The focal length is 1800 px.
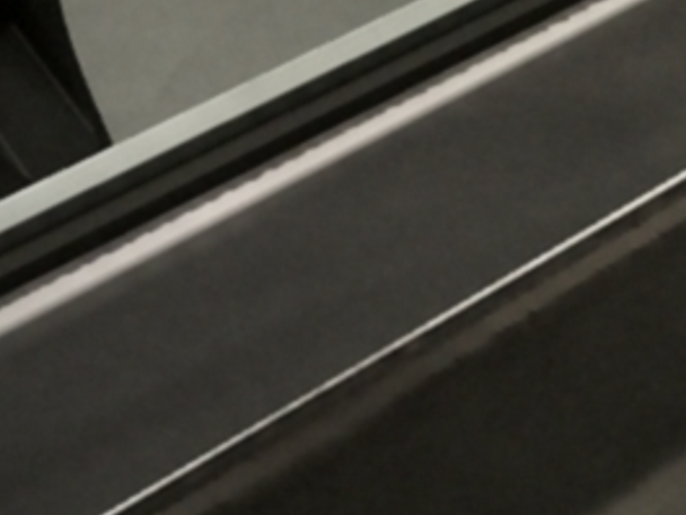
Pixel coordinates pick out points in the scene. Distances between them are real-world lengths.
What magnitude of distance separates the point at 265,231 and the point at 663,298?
21.5cm

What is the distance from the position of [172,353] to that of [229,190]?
45 mm

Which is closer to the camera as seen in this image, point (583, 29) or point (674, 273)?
point (583, 29)

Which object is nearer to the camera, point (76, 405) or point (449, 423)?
point (76, 405)

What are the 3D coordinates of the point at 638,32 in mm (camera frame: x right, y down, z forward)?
(78, -60, 475)

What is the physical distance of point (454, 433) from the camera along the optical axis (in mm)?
553

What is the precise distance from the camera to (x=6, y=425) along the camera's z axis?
0.404m

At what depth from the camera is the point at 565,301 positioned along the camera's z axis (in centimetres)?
59.1

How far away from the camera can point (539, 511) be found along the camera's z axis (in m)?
0.537

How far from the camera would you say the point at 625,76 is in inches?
19.17

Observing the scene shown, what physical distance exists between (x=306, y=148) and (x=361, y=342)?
8.3cm

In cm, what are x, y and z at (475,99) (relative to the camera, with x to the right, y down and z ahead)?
(3.3, -3.9, 44.4)

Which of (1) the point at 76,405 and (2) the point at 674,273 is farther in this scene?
(2) the point at 674,273

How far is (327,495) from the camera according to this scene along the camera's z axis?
0.535 meters

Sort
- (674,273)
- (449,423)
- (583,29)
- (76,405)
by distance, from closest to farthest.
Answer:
1. (76,405)
2. (583,29)
3. (449,423)
4. (674,273)

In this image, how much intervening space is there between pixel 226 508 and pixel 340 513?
0.110 ft

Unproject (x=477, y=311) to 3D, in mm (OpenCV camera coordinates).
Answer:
(44, 18, 584)

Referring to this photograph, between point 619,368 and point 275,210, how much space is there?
0.635ft

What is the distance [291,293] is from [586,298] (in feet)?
0.566

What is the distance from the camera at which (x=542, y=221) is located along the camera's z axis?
0.511m

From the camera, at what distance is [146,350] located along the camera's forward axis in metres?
0.421

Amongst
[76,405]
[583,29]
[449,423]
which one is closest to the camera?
[76,405]

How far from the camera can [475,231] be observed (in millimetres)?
489
